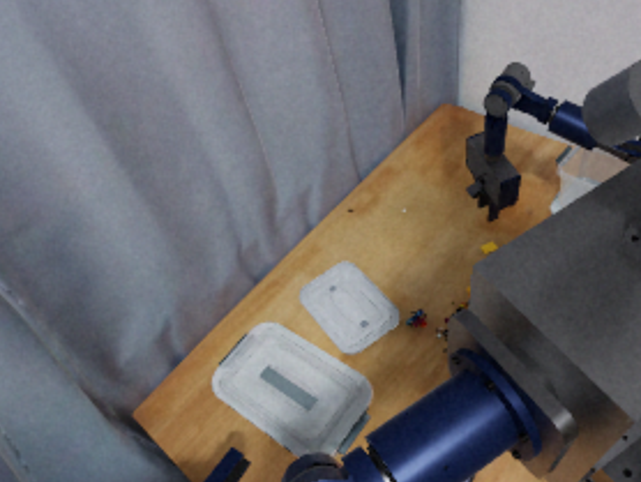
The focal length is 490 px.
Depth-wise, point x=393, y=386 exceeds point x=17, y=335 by 31.5cm.
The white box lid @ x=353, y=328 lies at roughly 119.1cm from the camera.
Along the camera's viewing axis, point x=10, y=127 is 75.2cm out.
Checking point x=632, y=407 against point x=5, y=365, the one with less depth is point x=632, y=407.
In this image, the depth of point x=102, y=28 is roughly 78.2cm.
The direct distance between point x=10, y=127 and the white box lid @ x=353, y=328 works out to 77.7cm.
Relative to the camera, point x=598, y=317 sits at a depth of 37.5cm.
